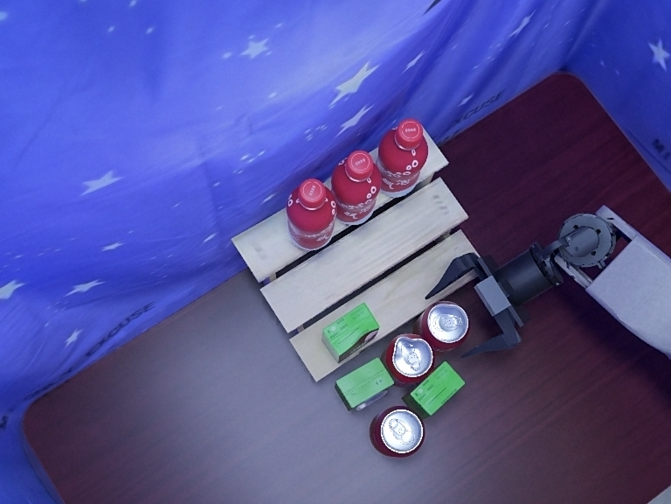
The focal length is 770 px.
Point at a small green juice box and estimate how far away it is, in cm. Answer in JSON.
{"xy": [366, 392], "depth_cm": 101.4}
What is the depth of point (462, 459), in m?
1.100
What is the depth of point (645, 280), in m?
0.909
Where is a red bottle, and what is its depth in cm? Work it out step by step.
Pixel: (301, 228)
Edge pixels: (287, 217), (335, 217)
Apparent size = 335 − 287 = 48 px
Physical size ≈ 5.4 cm
Depth = focal length × physical size ÷ apparent size = 770 × 5.4 ÷ 48 = 86.6 cm
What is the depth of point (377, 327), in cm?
97.7
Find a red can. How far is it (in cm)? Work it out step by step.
Pixel: (451, 330)
Edge pixels: (426, 309), (461, 343)
Apparent size = √((461 − 426)² + (343 − 309)²) = 49 px
Physical size ≈ 6.5 cm
Depth = focal length × physical size ÷ apparent size = 770 × 6.5 ÷ 49 = 102.1 cm
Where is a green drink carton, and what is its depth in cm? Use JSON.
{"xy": [344, 341], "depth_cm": 97.1}
